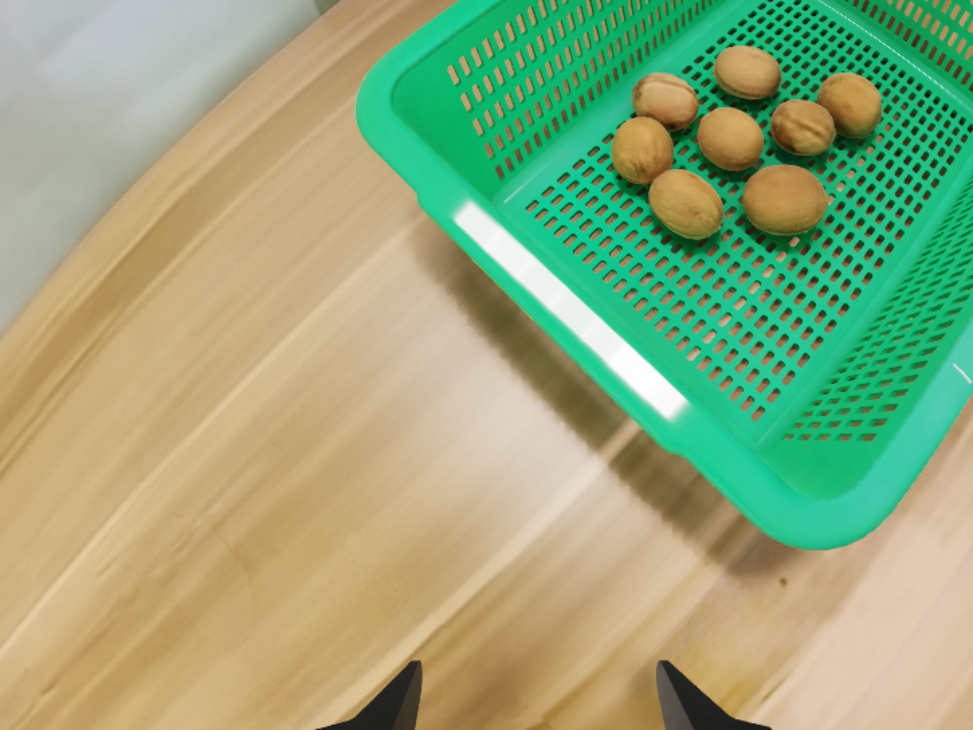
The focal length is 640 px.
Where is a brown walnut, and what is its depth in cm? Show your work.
Position in the image: (681, 203)
Edges: (659, 176), (714, 232)
Span in pixels = √((714 - 659)² + (232 - 176)²) = 78 px
Physical span ≈ 3.8 cm
Distance = focal length · physical span / span in pixels = 640 · 3.8 / 78 = 31.2 cm
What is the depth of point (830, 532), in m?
0.168
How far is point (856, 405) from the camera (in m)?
0.222
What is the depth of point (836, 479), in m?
0.188
